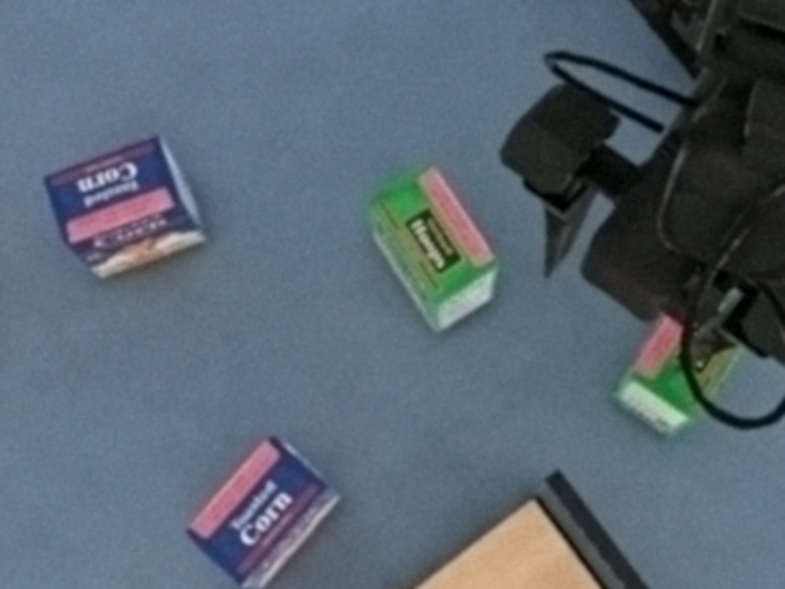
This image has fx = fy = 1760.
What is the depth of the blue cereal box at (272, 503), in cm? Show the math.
Physical span ≈ 7.4 cm
Opposite edges: (218, 565), (308, 464)
Span in pixels = √((308 - 218)² + (565 - 464)²) = 135 px
Depth = focal length × physical span / span in pixels = 1760 × 7.4 / 135 = 96.5 cm
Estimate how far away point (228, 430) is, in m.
1.121
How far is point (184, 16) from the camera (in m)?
1.198
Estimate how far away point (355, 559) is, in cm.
109.6
